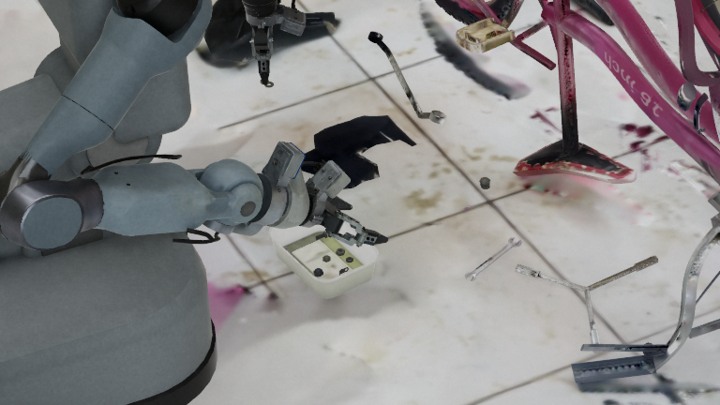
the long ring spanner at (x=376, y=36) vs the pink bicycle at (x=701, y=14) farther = The long ring spanner.
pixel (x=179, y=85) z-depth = 12 feet.
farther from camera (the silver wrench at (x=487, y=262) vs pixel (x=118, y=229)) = The silver wrench at (x=487, y=262).
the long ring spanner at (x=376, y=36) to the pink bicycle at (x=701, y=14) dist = 3 feet.
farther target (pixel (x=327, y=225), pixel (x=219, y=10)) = Pixel (x=219, y=10).
